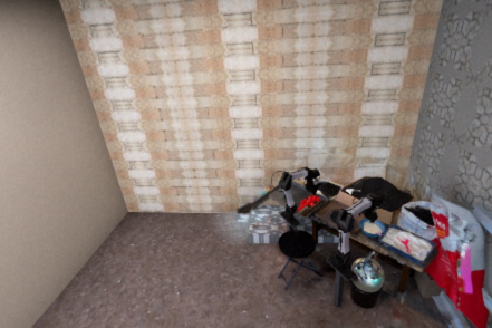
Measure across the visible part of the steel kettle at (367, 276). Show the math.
Actual span ≈ 22.8 cm
Edges: (367, 259), (367, 292)
Apparent span = 292 − 259 = 33 px
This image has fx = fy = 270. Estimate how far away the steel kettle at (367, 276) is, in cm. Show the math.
Depth = focal length × actual span / apparent span = 270 × 22.8 / 33 = 186.5 cm
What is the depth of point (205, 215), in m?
3.204
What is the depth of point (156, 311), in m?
2.118
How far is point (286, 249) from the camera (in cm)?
209.9
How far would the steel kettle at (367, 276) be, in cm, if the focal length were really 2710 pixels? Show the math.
Depth = focal length × actual span / apparent span = 2710 × 22.8 / 33 = 1872.4 cm
